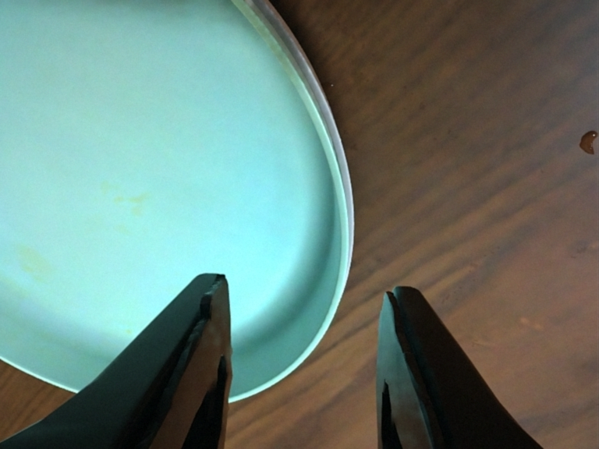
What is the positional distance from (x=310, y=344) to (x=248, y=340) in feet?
0.132

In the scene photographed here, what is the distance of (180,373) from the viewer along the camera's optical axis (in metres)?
0.066

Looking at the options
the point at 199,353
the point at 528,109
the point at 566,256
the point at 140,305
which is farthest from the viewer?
the point at 140,305

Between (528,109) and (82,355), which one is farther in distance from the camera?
(82,355)

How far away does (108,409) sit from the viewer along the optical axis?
0.193 feet

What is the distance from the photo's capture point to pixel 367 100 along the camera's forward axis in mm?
193

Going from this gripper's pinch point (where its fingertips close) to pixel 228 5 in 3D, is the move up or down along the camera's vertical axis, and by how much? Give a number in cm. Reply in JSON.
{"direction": "up", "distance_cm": 6.8}

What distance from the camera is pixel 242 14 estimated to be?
0.175 metres

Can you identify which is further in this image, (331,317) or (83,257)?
(83,257)

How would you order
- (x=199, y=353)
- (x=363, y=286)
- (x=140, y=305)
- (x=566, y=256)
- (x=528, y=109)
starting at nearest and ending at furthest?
1. (x=199, y=353)
2. (x=528, y=109)
3. (x=566, y=256)
4. (x=363, y=286)
5. (x=140, y=305)

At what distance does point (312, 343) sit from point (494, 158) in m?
0.076

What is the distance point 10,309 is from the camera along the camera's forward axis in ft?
0.891

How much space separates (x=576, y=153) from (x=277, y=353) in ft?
0.364

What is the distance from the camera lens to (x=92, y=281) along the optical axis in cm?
25.3

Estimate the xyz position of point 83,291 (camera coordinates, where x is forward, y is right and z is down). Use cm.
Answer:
(25.7, -8.0, 2.5)

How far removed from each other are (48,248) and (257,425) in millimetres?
110

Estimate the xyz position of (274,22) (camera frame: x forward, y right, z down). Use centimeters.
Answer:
(16.4, -0.6, -4.7)

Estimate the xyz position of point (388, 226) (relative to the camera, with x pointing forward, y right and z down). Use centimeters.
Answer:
(21.4, 2.7, 0.1)

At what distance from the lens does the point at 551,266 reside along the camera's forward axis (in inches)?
8.08

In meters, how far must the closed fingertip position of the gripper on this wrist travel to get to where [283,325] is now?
0.136

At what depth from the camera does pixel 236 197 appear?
8.27 inches

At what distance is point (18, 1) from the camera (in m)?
0.193

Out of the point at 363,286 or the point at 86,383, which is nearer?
the point at 363,286

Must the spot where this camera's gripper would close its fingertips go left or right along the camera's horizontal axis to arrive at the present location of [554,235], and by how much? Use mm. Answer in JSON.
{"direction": "right", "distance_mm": 72}

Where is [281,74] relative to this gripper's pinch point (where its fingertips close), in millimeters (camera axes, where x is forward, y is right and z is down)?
(85, -6, -52)

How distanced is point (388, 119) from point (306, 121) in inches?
0.94

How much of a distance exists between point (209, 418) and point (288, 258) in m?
0.129
